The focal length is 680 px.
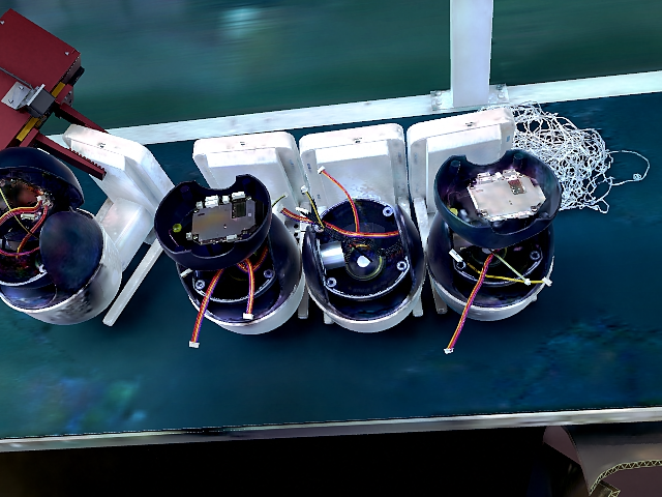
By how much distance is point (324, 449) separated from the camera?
1432 mm

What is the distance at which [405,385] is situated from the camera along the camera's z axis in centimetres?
68.7

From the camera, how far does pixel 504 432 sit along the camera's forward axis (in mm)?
1395

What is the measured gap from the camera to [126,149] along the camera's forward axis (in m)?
0.70

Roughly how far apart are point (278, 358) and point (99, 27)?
757 millimetres

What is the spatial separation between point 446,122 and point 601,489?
394mm

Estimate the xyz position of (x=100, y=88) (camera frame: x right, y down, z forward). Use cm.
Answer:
(-36.1, -25.1, 107.5)

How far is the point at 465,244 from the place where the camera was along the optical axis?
615 millimetres

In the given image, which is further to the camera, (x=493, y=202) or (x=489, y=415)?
(x=489, y=415)

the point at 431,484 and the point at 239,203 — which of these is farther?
the point at 431,484

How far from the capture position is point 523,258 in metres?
0.64

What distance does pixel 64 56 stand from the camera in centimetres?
72.7

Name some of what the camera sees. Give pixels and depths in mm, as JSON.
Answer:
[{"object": "white base housing", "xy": [352, 184], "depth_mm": 736}, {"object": "dark rounded cover", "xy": [226, 213], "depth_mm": 609}]

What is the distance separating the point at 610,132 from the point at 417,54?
308 mm

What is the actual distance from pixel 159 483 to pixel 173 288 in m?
0.80

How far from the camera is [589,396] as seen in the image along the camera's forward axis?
2.135 ft

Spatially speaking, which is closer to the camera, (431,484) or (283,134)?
(283,134)

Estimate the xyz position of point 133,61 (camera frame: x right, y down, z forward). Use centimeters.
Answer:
(-31.8, -30.2, 110.6)
